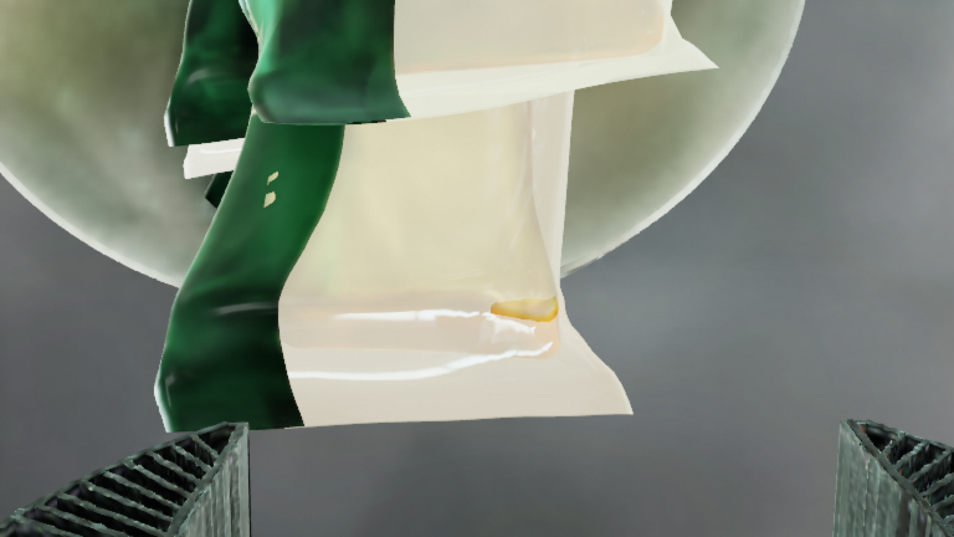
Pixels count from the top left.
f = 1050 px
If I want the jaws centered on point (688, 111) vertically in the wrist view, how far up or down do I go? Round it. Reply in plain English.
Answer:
In the wrist view, the vertical jog that puts the tool tip in line with point (688, 111) is 0.04 metres up.
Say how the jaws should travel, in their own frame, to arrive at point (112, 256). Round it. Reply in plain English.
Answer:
In gripper coordinates, the offset from the fingertips to point (112, 256) is 0.11 metres to the left, 0.01 metres up and 0.11 metres forward.
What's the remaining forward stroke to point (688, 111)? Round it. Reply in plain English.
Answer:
In the pointing direction, the distance still to close between the jaws and point (688, 111) is 0.20 metres.
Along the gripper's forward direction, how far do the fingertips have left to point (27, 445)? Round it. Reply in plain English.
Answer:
The forward offset of point (27, 445) from the gripper's fingertips along the tool axis is 0.21 metres.
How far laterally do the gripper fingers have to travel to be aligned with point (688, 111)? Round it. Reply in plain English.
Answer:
I need to move sideways to line up with point (688, 111), and the move is 0.07 metres to the right.
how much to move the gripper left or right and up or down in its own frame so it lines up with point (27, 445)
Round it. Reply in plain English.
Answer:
To line the gripper up with point (27, 445) in its own frame, it should move 0.19 metres to the left and 0.09 metres down.
